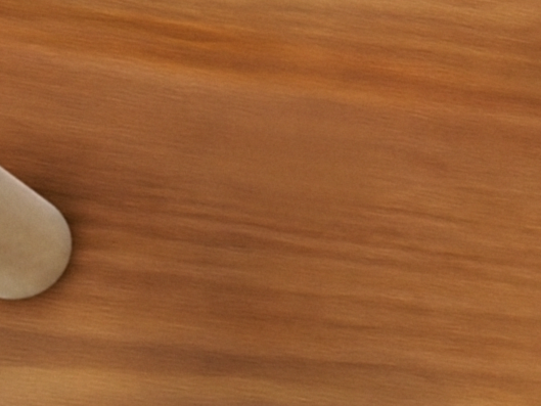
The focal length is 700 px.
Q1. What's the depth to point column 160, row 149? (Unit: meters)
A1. Its depth is about 0.215 meters.

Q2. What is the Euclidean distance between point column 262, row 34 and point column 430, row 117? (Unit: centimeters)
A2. roughly 6.1 centimeters

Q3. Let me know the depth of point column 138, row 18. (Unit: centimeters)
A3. The depth is 22.5 centimeters.

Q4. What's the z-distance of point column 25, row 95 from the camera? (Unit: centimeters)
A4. 21.4 centimeters.

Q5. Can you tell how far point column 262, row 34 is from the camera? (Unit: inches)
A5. 9.0 inches from the camera.

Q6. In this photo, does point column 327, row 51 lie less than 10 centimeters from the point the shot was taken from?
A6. No.

